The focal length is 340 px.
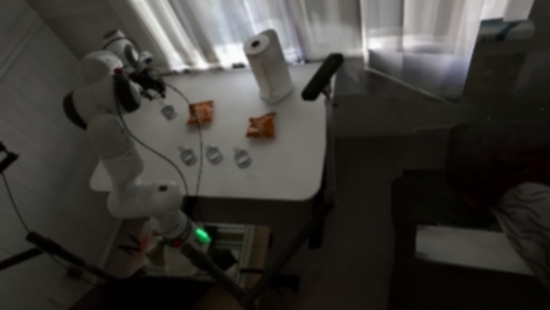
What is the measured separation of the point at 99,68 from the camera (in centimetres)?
102.6

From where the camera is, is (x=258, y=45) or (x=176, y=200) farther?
(x=258, y=45)

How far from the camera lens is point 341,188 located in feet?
7.21

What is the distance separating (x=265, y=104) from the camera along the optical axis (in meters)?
1.74

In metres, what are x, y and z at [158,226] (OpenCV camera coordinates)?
(-0.402, 0.245, 1.162)

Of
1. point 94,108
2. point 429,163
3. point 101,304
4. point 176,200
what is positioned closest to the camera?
point 94,108

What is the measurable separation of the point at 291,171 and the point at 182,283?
619 mm

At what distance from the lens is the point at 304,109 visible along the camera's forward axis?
1.65 meters

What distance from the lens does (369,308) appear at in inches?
68.51

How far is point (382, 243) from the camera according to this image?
75.68 inches

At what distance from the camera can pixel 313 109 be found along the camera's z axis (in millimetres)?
1635

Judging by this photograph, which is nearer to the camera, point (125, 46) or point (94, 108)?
point (94, 108)

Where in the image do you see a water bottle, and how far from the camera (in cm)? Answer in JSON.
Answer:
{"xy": [244, 164], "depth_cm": 138.7}

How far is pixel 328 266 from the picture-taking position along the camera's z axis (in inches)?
75.78

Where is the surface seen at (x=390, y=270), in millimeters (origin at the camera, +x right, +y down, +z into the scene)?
(624, 623, 1825)

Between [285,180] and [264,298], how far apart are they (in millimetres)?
857

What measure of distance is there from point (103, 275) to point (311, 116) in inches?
42.67

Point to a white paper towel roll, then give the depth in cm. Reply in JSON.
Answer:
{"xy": [263, 45], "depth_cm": 153.8}

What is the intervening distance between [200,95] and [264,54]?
1.825ft
